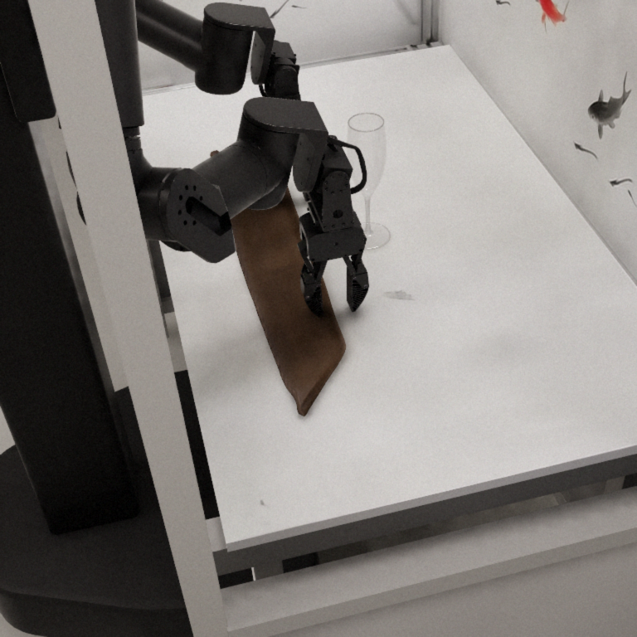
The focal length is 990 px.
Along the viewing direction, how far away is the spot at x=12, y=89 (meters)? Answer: 1.19 metres
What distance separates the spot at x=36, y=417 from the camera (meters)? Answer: 1.57 metres
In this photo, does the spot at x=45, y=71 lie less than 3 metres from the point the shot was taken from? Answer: yes
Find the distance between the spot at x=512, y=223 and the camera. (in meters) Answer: 1.62 metres
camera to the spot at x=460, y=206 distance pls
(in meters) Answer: 1.66 metres
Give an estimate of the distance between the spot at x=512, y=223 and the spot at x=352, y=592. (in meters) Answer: 0.70 metres
